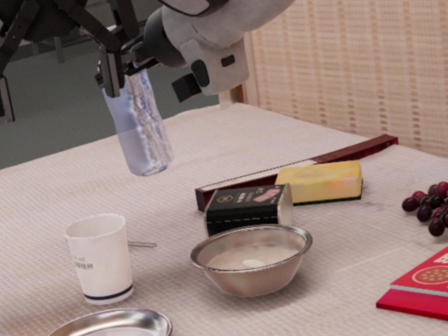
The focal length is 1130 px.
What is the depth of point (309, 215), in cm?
142.8
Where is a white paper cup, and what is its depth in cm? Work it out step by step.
Pixel: (94, 262)
Endpoints: (93, 215), (102, 304)
Apparent size = sqrt((102 - 93)**2 + (304 - 215)**2) = 89 px
True size ~ 10.7 cm
Distance = focal length * true size / apparent size = 1130 * 10.7 / 89 = 135.9 cm
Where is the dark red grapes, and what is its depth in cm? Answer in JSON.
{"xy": [433, 202], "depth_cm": 131.9}
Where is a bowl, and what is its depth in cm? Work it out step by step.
Pixel: (246, 280)
Endpoints: (198, 267), (303, 254)
Apparent size = sqrt((303 - 198)**2 + (267 - 254)**2) = 106 px
True size ~ 11.2 cm
Distance = focal length * true size / apparent size = 1130 * 11.2 / 106 = 119.4 cm
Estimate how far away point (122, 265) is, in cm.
127.5
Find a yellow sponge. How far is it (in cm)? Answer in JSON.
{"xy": [313, 182], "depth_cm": 144.7}
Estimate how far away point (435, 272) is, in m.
1.161
